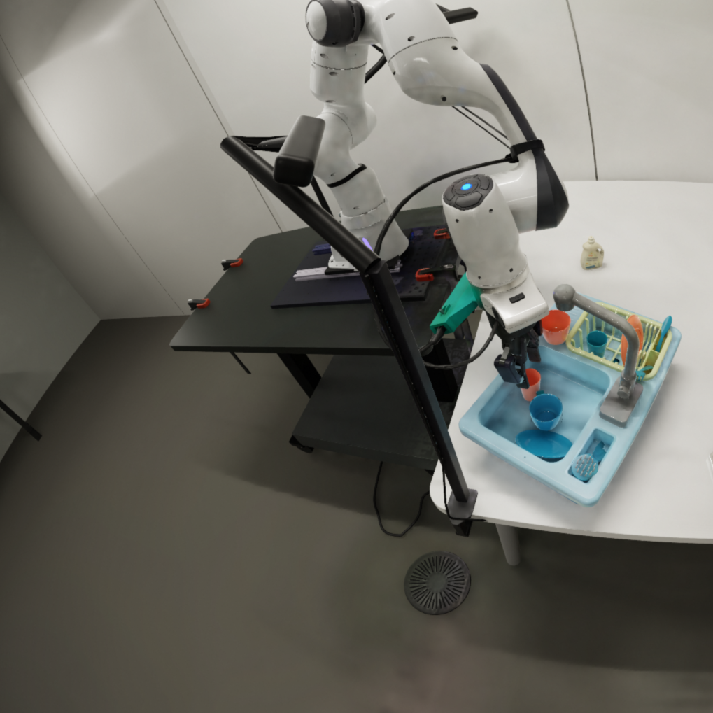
Q1. What is the depth value of the blue cup @ column 543, row 409 (feet)?
A1. 2.2 ft.

Q2. What is the depth value of the surface at column 360, row 392 (feet)?
A2. 5.2 ft.

Q3. What is the depth value of the surface at column 188, row 631 (feet)?
A3. 4.3 ft.

Q4. What is the depth value of the blue plate @ column 534, row 438 (feet)?
A4. 2.1 ft.

Q5. What is the depth value of the surface at column 392, row 600 (feet)?
A5. 3.8 ft.

Q6. What is the depth value of the surface at column 254, row 520 (feet)?
A6. 5.2 ft.

Q7. How far apart are the blue plate @ column 534, row 438 and the blue cup @ column 543, row 409 in real space, point to point (feet)?
A7. 0.2 ft.

Q8. Need depth of the surface at column 197, row 648 from the camera. (in feet)
A8. 4.1 ft.

